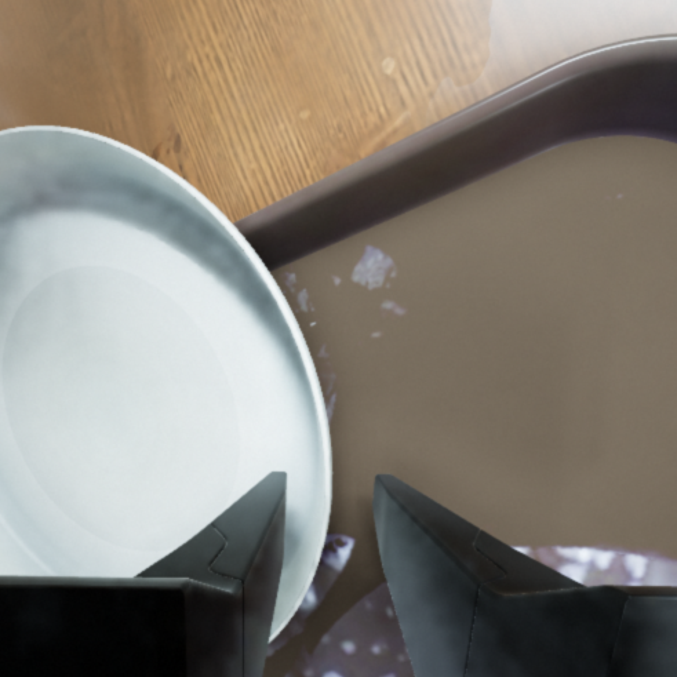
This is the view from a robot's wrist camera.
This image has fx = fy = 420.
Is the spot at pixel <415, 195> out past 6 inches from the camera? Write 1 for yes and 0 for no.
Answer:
0
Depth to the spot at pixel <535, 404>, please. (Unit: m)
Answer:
It's about 0.116 meters away.
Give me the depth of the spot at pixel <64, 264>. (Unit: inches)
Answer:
5.6 inches from the camera.
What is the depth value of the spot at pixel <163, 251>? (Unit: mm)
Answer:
Its depth is about 131 millimeters.
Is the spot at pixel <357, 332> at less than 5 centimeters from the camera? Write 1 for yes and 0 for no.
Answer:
0
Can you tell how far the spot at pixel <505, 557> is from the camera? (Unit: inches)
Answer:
It's 2.6 inches away.
